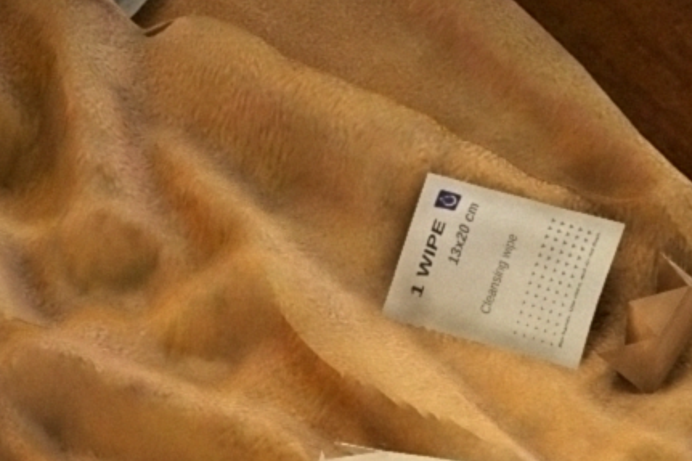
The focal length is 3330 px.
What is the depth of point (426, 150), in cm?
128.3
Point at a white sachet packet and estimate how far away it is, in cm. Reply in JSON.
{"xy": [469, 261], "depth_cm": 126.6}
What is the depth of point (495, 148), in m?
1.327
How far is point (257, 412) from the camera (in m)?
1.224
